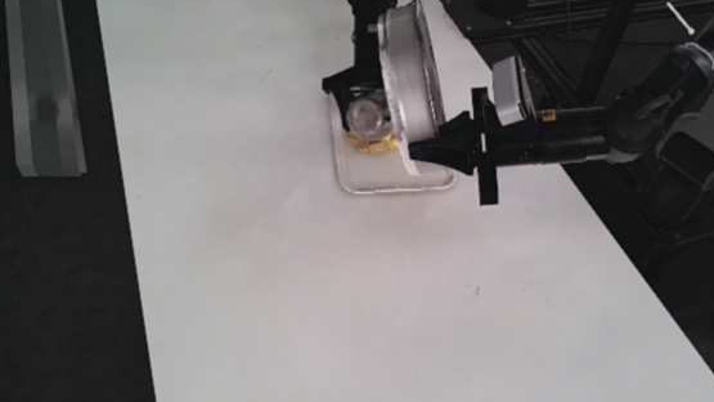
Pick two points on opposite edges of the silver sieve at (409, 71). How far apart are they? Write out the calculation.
True size ≈ 19.0 cm
Opposite edges: (397, 6), (428, 174)
Size in the image = √((428 - 397)² + (174 - 6)²) = 171 px
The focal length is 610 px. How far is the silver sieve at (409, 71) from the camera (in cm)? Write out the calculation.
Distance from the camera = focal length × true size / size in the image = 610 × 19.0 / 171 = 67.8 cm
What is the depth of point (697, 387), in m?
0.81
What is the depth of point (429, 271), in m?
0.88
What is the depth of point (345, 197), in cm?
95.4
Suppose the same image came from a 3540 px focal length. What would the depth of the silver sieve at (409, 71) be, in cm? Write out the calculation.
Distance from the camera = focal length × true size / size in the image = 3540 × 19.0 / 171 = 393.3 cm
